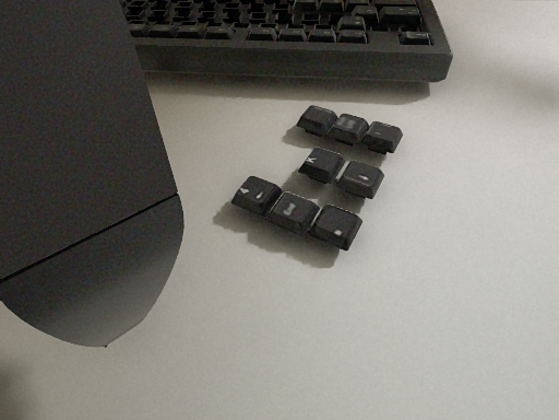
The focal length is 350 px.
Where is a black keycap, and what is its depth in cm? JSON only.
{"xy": [259, 194], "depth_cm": 15.1}
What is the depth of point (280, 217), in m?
0.144
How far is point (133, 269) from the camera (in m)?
0.058
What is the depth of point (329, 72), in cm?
21.5
